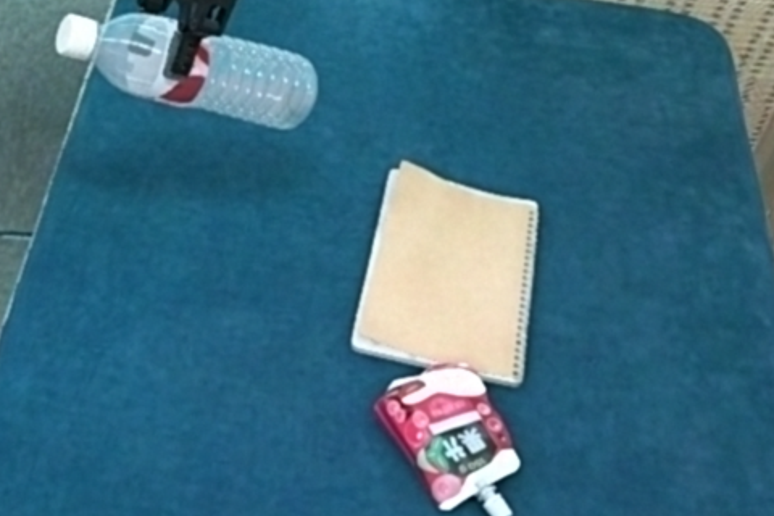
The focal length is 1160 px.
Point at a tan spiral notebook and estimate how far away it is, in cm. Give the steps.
Position in the image: (420, 303)
Endpoints: (371, 254), (531, 291)
Size in pixels = √((531 − 371)² + (291 − 254)²) = 164 px
True size ≈ 15.1 cm
Distance from the camera = focal length × true size / size in pixels = 1160 × 15.1 / 164 = 106.8 cm
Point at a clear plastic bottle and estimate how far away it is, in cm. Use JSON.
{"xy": [273, 81], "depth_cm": 97.3}
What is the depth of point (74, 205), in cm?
111.0
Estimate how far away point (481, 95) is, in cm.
125.7
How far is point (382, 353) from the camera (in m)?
1.015
